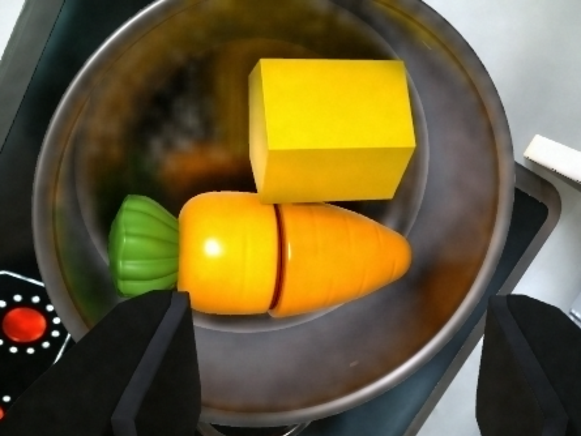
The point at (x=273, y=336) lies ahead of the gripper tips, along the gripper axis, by 8.7 cm.
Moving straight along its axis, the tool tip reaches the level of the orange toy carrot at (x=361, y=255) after 7.4 cm.
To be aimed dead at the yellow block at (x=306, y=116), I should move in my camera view up.
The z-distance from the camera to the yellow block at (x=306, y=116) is 16.6 cm.
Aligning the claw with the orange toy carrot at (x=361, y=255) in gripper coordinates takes 0.7 cm to the right and 1.7 cm down.
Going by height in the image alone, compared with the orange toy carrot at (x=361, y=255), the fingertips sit lower.
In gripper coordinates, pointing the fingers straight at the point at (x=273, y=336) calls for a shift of 2.1 cm to the left and 5.4 cm down.
